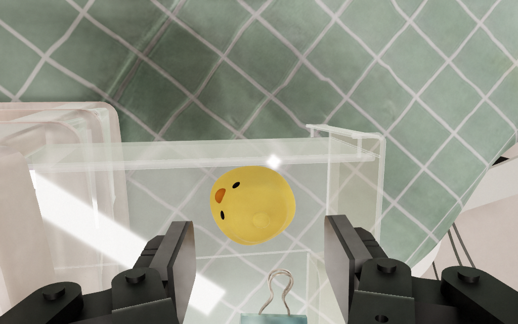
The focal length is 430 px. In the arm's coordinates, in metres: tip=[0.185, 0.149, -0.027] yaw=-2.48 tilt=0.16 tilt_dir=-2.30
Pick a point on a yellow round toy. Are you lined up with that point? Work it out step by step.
Yellow round toy: at (236, 206)
Where the gripper would land: (247, 219)
Error right in the image: about -0.004 m
Error up in the image: about 0.006 m
Image right, in the arm's axes = (cos(yaw), sin(yaw)) = (cos(-2.48), sin(-2.48)) = (-0.789, -0.614)
Image up, in the arm's axes = (-sin(yaw), cos(yaw)) = (0.614, -0.789)
Move = error right * image right + error up * image up = -0.004 * (-0.789, -0.614) + 0.006 * (0.614, -0.789) = (0.007, -0.002) m
Goal = tip + move = (0.185, 0.149) + (0.007, -0.002) = (0.192, 0.147) m
Distance to move = sqrt(0.007^2 + (-0.002)^2) = 0.007 m
Lined up (within 0.02 m)? 0.007 < 0.02, so yes
